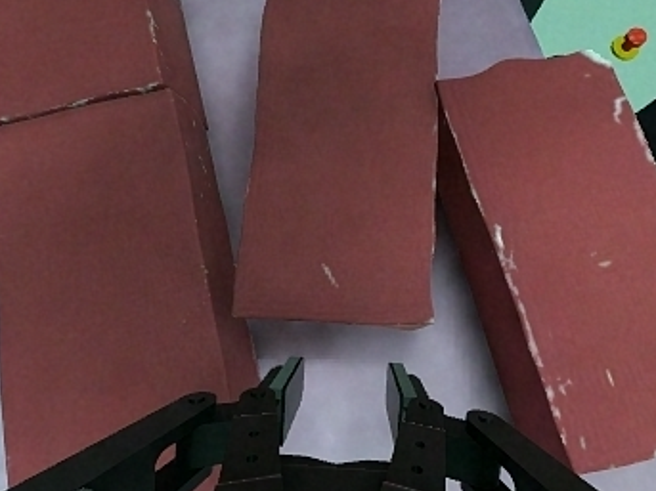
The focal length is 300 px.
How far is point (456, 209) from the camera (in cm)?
20.8
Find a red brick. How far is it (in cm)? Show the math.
Location: (329, 83)
Endpoints: (254, 140), (437, 154)
Span in the image = √((437 - 254)² + (154 - 140)²) = 184 px
Real span ≈ 11.4 cm
Depth = focal length × real span / span in the image = 300 × 11.4 / 184 = 18.6 cm
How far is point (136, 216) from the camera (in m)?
0.17
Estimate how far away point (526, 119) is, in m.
0.18
